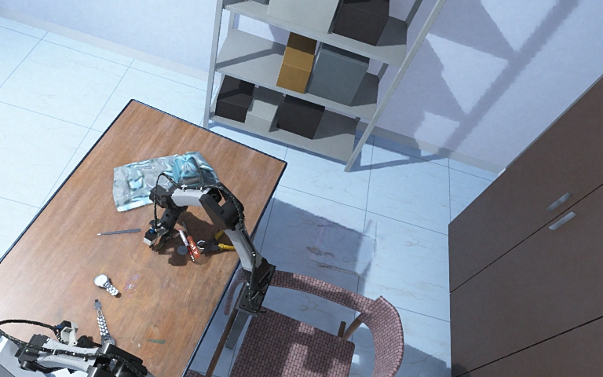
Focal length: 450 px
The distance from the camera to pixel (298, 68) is 2.53 metres.
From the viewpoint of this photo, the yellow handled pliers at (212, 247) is 1.71 metres away.
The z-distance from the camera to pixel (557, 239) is 1.95 metres.
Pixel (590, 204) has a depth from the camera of 1.83 metres.
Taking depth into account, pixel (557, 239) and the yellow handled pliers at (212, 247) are 1.46 metres apart.
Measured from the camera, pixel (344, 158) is 3.05 metres away.
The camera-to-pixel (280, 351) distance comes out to 1.97 metres.
